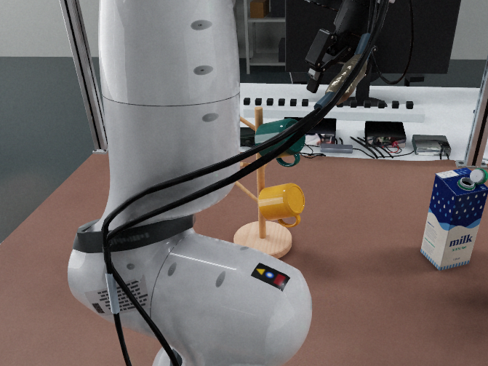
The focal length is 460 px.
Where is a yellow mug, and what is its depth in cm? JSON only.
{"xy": [276, 205], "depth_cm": 95.3}
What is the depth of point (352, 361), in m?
0.798
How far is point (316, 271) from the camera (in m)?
1.000
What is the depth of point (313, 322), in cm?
87.8
